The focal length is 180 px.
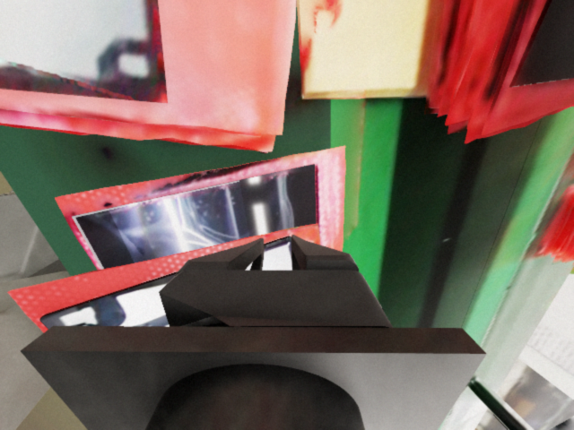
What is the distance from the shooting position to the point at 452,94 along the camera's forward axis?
0.242 m

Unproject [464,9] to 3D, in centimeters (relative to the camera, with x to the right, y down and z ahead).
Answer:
(21.6, -25.1, 21.4)

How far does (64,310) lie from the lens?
0.160 meters

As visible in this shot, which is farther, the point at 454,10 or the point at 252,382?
the point at 454,10

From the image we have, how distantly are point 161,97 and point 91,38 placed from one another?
0.042 metres

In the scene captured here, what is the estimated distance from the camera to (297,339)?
41 millimetres

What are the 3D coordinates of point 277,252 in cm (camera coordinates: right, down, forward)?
(-1.1, 4.2, 19.7)

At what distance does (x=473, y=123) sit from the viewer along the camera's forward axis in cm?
18.7

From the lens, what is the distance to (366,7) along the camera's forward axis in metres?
0.225

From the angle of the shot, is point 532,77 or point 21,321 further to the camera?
point 21,321

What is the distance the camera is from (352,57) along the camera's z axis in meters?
0.240

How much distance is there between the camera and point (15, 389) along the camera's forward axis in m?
0.291

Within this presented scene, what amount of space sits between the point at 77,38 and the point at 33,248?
75.4 cm

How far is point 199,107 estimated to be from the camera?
13.1 cm

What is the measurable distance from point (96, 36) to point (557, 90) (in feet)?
1.321

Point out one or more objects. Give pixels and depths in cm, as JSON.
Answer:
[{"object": "red bubble sleeve", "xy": [25, 299], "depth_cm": 15.6}]

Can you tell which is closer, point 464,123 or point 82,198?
point 82,198

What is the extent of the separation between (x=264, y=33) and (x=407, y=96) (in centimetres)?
26.1
